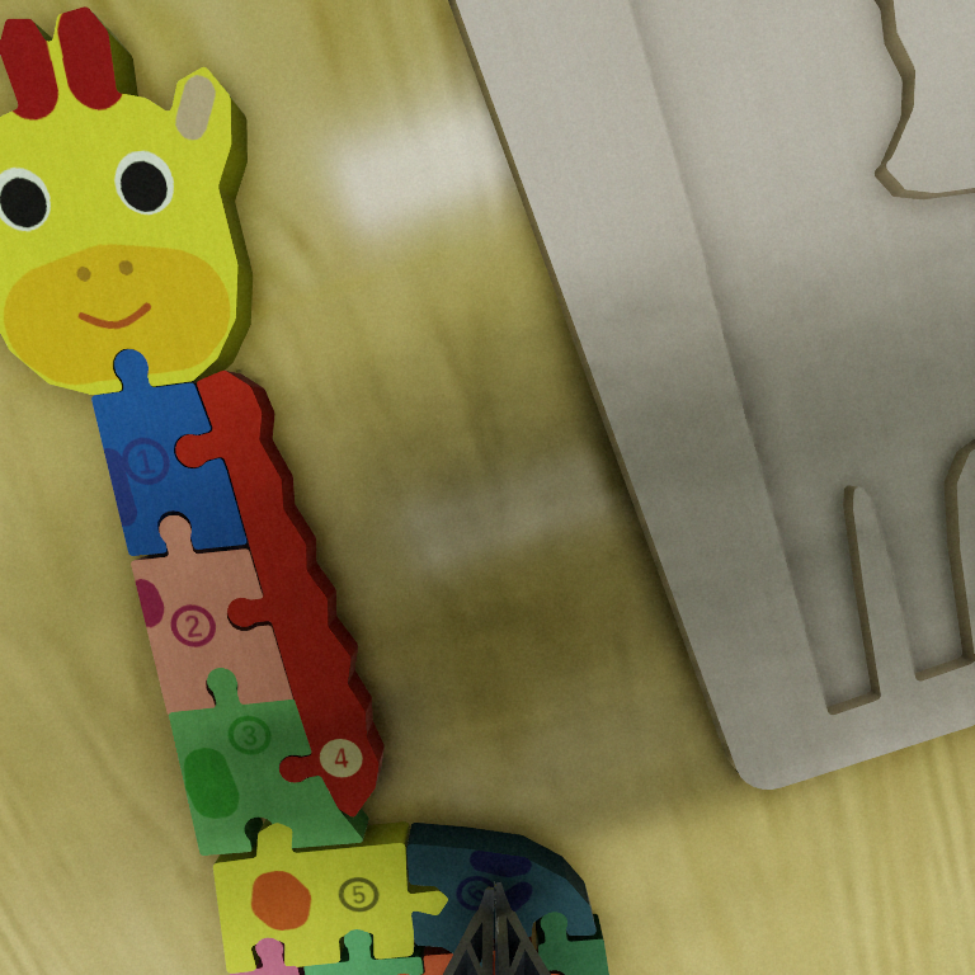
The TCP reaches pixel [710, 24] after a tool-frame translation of 43 mm to the right, 183 mm up and 8 mm forward.
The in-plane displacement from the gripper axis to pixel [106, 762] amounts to 100 mm to the left and 17 mm up.
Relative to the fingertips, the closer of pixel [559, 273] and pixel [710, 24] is pixel [559, 273].
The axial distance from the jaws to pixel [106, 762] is 11 mm.
